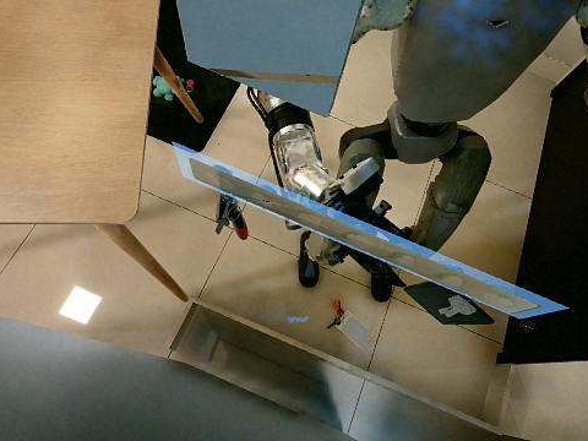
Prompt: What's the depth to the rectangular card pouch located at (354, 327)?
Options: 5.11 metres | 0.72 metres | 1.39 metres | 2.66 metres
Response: 1.39 metres

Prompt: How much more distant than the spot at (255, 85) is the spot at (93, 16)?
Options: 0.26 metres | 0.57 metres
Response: 0.57 metres

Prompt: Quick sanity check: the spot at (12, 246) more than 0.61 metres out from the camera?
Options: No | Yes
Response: Yes

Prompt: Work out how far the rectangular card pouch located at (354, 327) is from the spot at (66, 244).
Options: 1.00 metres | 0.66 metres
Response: 1.00 metres

